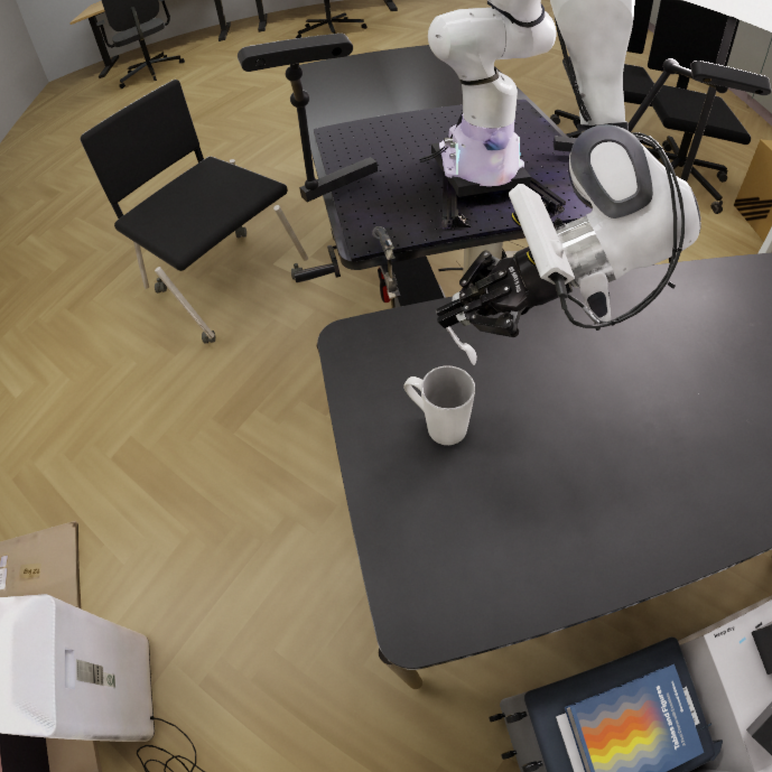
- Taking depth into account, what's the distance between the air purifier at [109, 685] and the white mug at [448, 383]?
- around 1.184 m
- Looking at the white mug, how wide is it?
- around 0.095 m
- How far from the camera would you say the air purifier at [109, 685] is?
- around 1.174 m
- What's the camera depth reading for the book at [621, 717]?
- around 0.897 m
